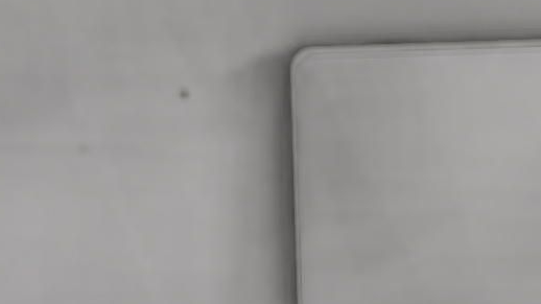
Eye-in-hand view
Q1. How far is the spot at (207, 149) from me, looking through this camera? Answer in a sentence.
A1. By my estimate, the spot at (207, 149) is 12.4 cm from the camera.

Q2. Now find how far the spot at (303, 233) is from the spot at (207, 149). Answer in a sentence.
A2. The distance from the spot at (207, 149) to the spot at (303, 233) is 2.1 cm.

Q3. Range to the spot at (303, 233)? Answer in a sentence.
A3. The range from the camera to the spot at (303, 233) is 11.3 cm.

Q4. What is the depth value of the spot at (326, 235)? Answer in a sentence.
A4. The range from the camera to the spot at (326, 235) is 11.3 cm.

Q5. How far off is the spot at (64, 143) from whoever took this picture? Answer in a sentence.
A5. The image puts the spot at (64, 143) at a depth of 12.4 cm.

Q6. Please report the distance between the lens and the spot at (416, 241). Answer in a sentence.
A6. The image puts the spot at (416, 241) at a depth of 11.3 cm.

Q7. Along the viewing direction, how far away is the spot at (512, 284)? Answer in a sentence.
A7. The estimated depth of the spot at (512, 284) from the camera is 11.4 cm.

